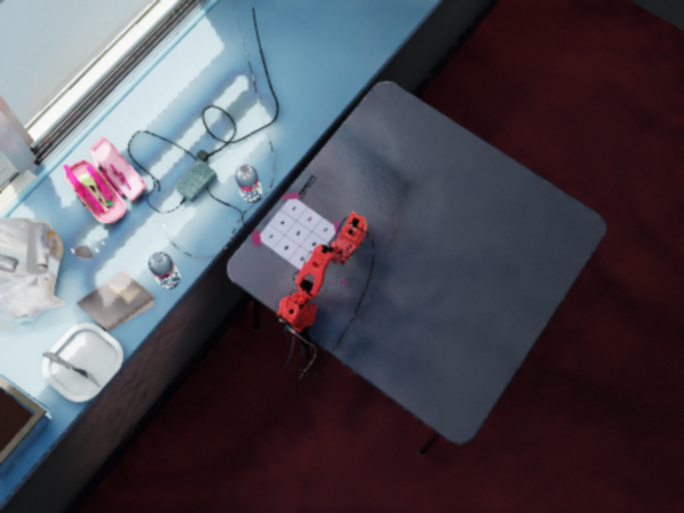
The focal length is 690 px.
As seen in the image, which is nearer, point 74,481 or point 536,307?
point 536,307

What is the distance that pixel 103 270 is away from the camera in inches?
81.04

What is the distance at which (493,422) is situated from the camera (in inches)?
103.03

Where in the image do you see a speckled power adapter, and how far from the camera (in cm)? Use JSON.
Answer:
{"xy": [189, 189], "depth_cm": 212.1}

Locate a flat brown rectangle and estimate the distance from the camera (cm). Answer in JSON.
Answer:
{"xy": [112, 302], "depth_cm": 201.8}

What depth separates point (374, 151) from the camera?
219.4 centimetres

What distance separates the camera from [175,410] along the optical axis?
8.465ft

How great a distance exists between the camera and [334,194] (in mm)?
2136

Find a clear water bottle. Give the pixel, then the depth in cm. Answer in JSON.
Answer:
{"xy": [251, 191], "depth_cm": 207.3}

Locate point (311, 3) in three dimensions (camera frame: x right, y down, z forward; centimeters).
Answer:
(-10.6, -89.2, 243.6)

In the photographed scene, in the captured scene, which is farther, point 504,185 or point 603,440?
point 603,440

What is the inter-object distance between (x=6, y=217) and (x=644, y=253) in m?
2.421

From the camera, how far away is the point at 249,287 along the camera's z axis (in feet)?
6.620

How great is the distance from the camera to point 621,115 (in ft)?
10.246

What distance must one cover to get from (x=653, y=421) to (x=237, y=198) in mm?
1792

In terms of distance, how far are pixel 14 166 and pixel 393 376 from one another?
1.296 metres

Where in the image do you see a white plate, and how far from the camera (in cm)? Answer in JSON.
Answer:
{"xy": [102, 352], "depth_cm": 197.0}

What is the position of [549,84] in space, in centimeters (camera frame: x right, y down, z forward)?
(95.1, -78.6, 316.4)

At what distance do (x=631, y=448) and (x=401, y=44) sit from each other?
5.634 ft

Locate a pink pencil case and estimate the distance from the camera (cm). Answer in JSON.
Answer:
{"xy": [106, 159], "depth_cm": 216.3}

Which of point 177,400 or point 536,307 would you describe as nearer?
point 536,307

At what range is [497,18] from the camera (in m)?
3.283
